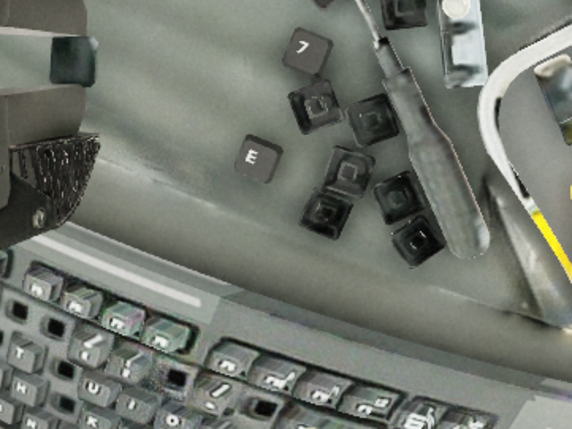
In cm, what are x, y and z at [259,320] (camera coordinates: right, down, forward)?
(-1.1, 4.3, 23.8)

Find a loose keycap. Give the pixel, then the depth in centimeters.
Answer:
(70, 54), 18.5 centimeters

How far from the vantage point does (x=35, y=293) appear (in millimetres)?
241

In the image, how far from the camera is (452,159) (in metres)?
0.215

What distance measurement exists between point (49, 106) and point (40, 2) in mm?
30

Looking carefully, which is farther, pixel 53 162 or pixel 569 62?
pixel 569 62

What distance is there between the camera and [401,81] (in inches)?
8.26

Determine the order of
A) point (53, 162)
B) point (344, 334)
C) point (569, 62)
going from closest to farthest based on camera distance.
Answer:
1. point (53, 162)
2. point (569, 62)
3. point (344, 334)

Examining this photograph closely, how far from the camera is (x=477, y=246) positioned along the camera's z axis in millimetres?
220

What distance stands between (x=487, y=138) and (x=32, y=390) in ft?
0.741

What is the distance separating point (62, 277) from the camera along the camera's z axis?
244 millimetres

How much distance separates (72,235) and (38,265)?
0.022 meters

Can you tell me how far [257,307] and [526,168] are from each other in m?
0.122

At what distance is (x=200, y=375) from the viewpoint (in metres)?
0.248

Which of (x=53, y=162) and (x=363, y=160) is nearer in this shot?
(x=53, y=162)

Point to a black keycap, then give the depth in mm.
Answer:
(314, 59), 219 mm

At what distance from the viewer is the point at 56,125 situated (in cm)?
16.5

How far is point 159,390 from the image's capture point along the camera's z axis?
0.827 ft

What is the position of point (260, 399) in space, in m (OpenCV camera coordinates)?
(-0.011, 0.080, 0.247)
